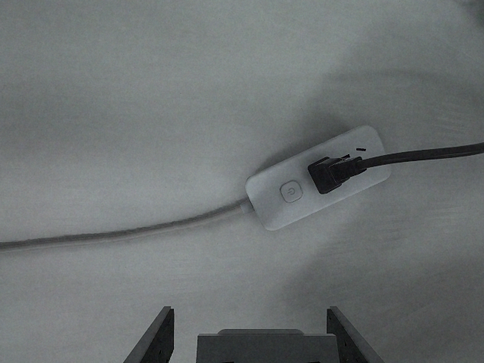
For the fingers to point right at the power strip cord @ (51, 243), the wrist-cam view says move up.
Aligning the claw with the black power plug in the gripper's own frame takes 5.8 cm right and 9.3 cm up.
To touch pixel (344, 107), the robot must shift its gripper 9.0 cm right, 15.4 cm up and 8.2 cm forward.
The in-plane displacement between the gripper axis and pixel (70, 233) amounts to 16.4 cm left and 3.6 cm up.
To face pixel (286, 189) head-on, the hand should translate 3.1 cm right and 7.8 cm up.
To be in line with the power strip cord @ (51, 243), the fingertips should slide 17.6 cm left.
